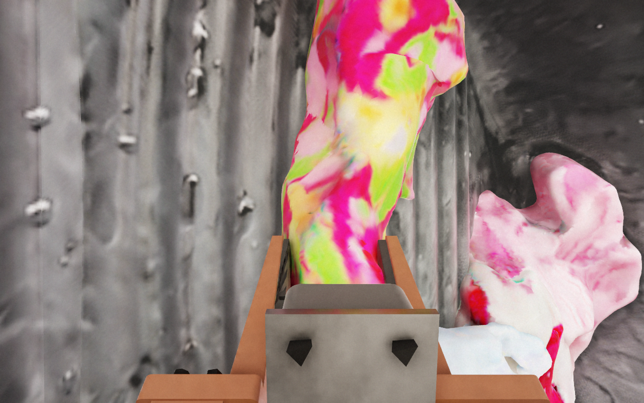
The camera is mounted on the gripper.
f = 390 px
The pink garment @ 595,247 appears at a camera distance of 0.324m.
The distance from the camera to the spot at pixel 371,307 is 0.066m.
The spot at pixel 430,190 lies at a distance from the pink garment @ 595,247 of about 0.162m.
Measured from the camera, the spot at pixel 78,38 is 0.145m away.
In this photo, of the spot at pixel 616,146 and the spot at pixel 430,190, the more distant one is the spot at pixel 616,146.
